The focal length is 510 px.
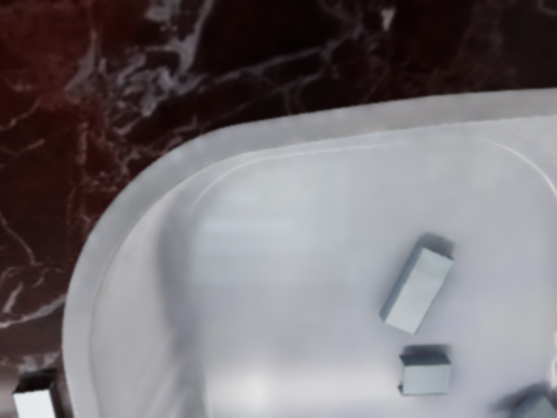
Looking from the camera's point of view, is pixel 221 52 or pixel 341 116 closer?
pixel 341 116

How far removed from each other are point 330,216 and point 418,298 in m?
0.04

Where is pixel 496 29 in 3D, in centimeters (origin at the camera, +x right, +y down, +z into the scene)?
(6.9, -5.6, 16.1)

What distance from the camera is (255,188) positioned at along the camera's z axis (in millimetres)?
166

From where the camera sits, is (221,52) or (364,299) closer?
(221,52)

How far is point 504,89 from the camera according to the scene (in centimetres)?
16.6

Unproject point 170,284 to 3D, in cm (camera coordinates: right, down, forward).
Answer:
(-3.6, 2.5, 17.0)

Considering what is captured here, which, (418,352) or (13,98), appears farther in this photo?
(418,352)

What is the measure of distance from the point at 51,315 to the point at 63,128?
6.4cm

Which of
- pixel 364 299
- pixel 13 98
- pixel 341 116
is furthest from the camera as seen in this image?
pixel 364 299

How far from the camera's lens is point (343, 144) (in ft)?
0.54

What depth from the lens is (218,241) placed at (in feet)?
0.56

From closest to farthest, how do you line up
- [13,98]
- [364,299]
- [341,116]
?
1. [341,116]
2. [13,98]
3. [364,299]

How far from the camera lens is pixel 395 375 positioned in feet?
0.61

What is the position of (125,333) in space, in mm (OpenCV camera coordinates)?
(-40, 33, 135)

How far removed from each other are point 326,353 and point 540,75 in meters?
0.12

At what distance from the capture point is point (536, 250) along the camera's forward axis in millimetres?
178

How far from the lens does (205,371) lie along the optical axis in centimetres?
18.1

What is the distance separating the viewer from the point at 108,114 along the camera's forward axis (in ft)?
0.53

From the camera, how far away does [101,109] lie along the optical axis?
16.0 centimetres

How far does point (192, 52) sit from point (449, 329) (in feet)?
0.42

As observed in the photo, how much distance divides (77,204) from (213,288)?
0.170ft

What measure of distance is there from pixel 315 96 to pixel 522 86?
0.07 meters
